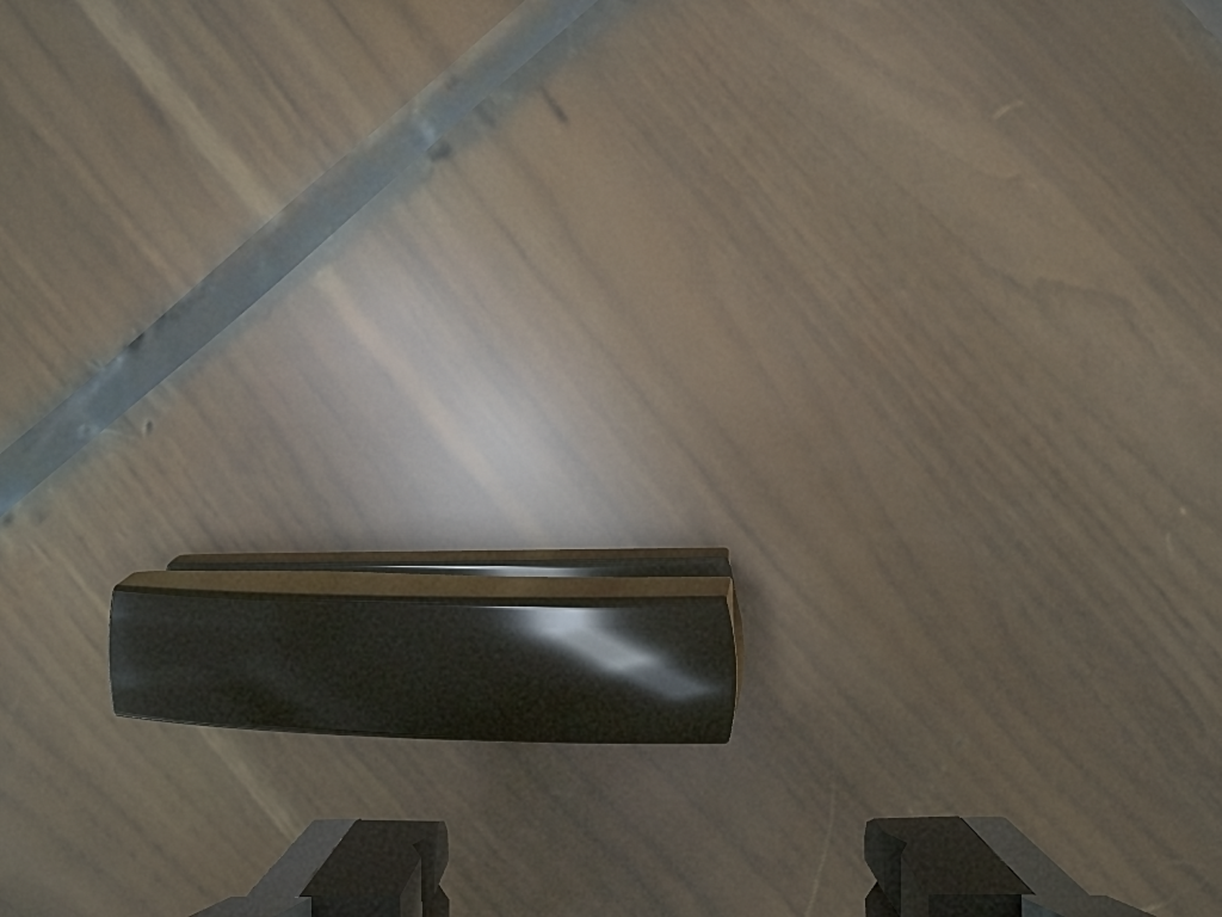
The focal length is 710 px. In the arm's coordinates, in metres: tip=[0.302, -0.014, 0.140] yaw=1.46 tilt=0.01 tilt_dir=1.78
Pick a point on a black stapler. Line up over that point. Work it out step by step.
Black stapler: pixel (301, 622)
Going straight down, the gripper lands at: (640, 705)
Error right in the image ≈ -0.072 m
Error up in the image ≈ 0.016 m
Image right, in the arm's axes = (cos(yaw), sin(yaw)) = (cos(1.46), sin(1.46)) = (0.111, 0.994)
Image up, in the arm's axes = (-sin(yaw), cos(yaw)) = (-0.994, 0.111)
Move = error right × image right + error up × image up = -0.072 × (0.111, 0.994) + 0.016 × (-0.994, 0.111) = (-0.024, -0.070) m
Goal = tip + move = (0.302, -0.014) + (-0.024, -0.070) = (0.278, -0.084) m
Length of the move = √((-0.024)² + (-0.070)²) = 0.074 m
Lined up to begin with (within 0.02 m)? 0.074 ≥ 0.02, so no
